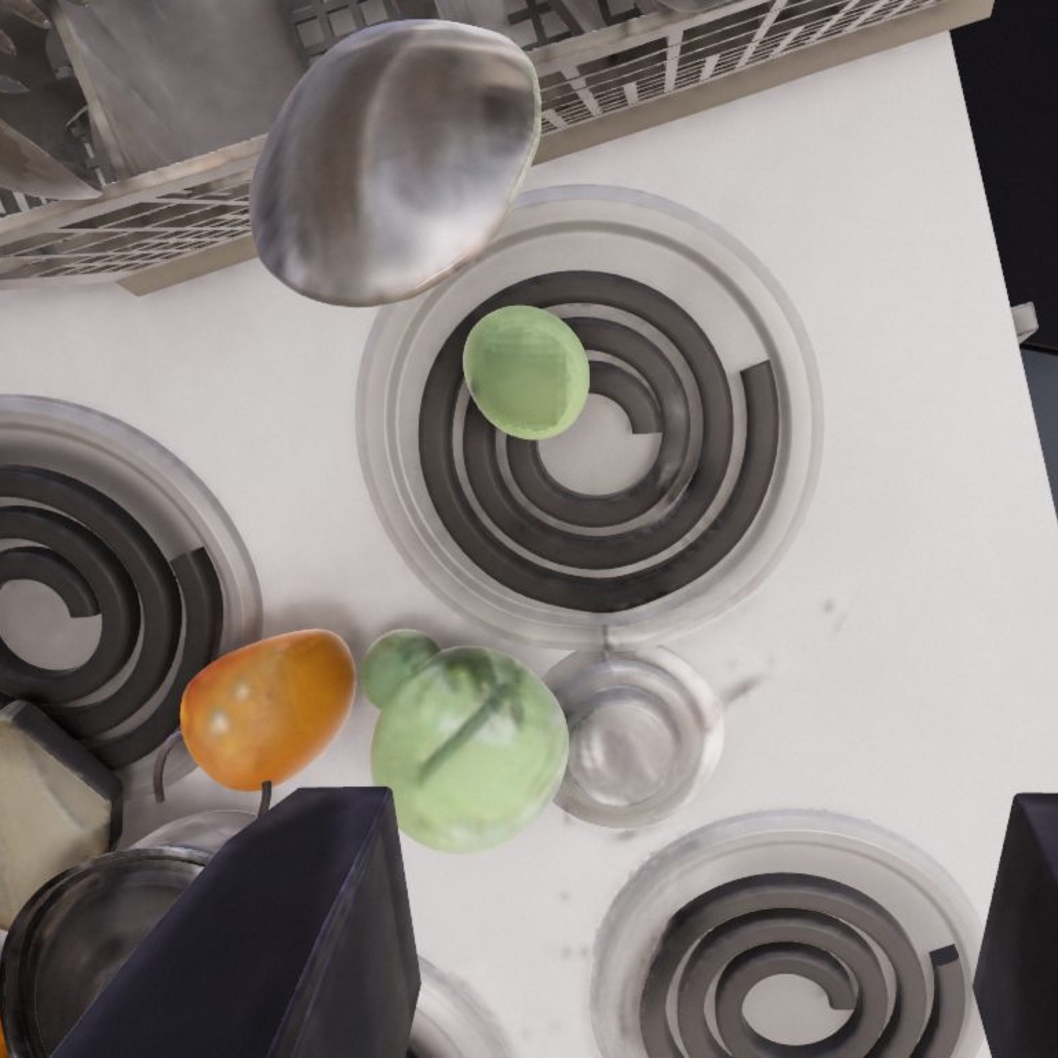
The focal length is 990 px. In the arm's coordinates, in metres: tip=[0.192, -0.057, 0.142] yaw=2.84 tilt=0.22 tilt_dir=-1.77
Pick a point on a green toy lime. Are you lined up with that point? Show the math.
Green toy lime: at (507, 364)
Spot straight below the gripper: (680, 472)
Offset right in the image ~ -0.040 m
Offset up in the image ~ 0.032 m
Image right, in the arm's axes = (cos(yaw), sin(yaw)) = (cos(2.84), sin(2.84)) = (-0.955, 0.297)
Image up, in the arm's axes = (-sin(yaw), cos(yaw)) = (-0.297, -0.955)
Move = offset right * image right + offset up * image up = -0.040 * (-0.955, 0.297) + 0.032 * (-0.297, -0.955) = (0.029, -0.042) m
Goal = tip + move = (0.192, -0.057) + (0.029, -0.042) = (0.221, -0.099) m
Distance to move = sqrt(0.029**2 + (-0.042)**2) = 0.051 m
Lined up (within 0.02 m)? 0.051 >= 0.02, so no
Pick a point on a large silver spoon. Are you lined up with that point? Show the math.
Large silver spoon: at (383, 212)
Spot straight below the gripper: (680, 472)
Offset right in the image ~ -0.033 m
Offset up in the image ~ 0.059 m
Image right, in the arm's axes = (cos(yaw), sin(yaw)) = (cos(2.84), sin(2.84)) = (-0.955, 0.297)
Image up, in the arm's axes = (-sin(yaw), cos(yaw)) = (-0.297, -0.955)
Move = offset right * image right + offset up * image up = -0.033 * (-0.955, 0.297) + 0.059 * (-0.297, -0.955) = (0.014, -0.066) m
Goal = tip + move = (0.192, -0.057) + (0.014, -0.066) = (0.206, -0.123) m
Distance to move = sqrt(0.014**2 + (-0.066)**2) = 0.067 m
Lined up (within 0.02 m)? 0.067 >= 0.02, so no
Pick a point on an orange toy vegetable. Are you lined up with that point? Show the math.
Orange toy vegetable: at (261, 725)
Spot straight below the gripper: (680, 472)
Offset right in the image ~ -0.105 m
Offset up in the image ~ -0.056 m
Image right, in the arm's axes = (cos(yaw), sin(yaw)) = (cos(2.84), sin(2.84)) = (-0.955, 0.297)
Image up, in the arm's axes = (-sin(yaw), cos(yaw)) = (-0.297, -0.955)
Move = offset right * image right + offset up * image up = -0.105 * (-0.955, 0.297) + (-0.056) * (-0.297, -0.955) = (0.117, 0.022) m
Goal = tip + move = (0.192, -0.057) + (0.117, 0.022) = (0.309, -0.035) m
Distance to move = sqrt(0.117**2 + 0.022**2) = 0.119 m
Lined up (within 0.02 m)? 0.119 >= 0.02, so no
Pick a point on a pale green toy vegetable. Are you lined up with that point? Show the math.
Pale green toy vegetable: at (447, 751)
Spot straight below the gripper: (680, 472)
Offset right in the image ~ -0.058 m
Offset up in the image ~ -0.062 m
Image right, in the arm's axes = (cos(yaw), sin(yaw)) = (cos(2.84), sin(2.84)) = (-0.955, 0.297)
Image up, in the arm's axes = (-sin(yaw), cos(yaw)) = (-0.297, -0.955)
Move = offset right * image right + offset up * image up = -0.058 * (-0.955, 0.297) + (-0.062) * (-0.297, -0.955) = (0.074, 0.042) m
Goal = tip + move = (0.192, -0.057) + (0.074, 0.042) = (0.266, -0.015) m
Distance to move = sqrt(0.074**2 + 0.042**2) = 0.085 m
Lined up (within 0.02 m)? 0.085 >= 0.02, so no
